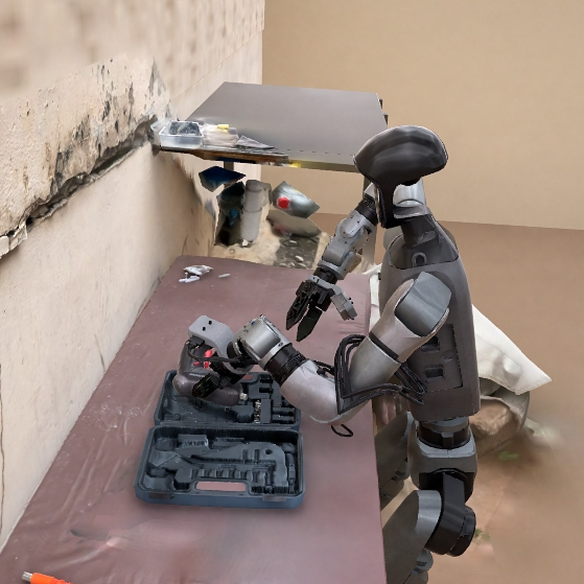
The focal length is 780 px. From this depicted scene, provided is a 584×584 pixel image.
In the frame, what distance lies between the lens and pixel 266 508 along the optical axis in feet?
3.759

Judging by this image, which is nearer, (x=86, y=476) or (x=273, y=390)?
(x=86, y=476)

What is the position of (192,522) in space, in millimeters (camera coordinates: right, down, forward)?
(-142, 331, 1116)

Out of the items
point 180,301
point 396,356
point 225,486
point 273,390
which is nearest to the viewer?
point 396,356

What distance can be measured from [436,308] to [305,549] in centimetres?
38.1

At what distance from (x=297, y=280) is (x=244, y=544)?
1.006m

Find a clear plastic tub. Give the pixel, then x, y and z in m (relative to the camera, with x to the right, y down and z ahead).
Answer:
[171, 137], at (-0.301, -0.387, 1.954)

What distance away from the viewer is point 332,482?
122.1cm

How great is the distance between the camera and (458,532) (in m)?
1.265

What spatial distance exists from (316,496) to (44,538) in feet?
1.296

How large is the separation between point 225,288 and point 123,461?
723 mm

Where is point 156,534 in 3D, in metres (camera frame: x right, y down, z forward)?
(-0.190, 0.339, 1.089)

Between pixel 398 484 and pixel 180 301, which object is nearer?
pixel 398 484

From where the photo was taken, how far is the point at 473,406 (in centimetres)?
127.5

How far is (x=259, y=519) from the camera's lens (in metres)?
1.129

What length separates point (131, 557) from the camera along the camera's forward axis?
104.5 centimetres

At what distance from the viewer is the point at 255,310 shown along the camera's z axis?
5.953 ft

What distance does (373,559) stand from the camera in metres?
1.064
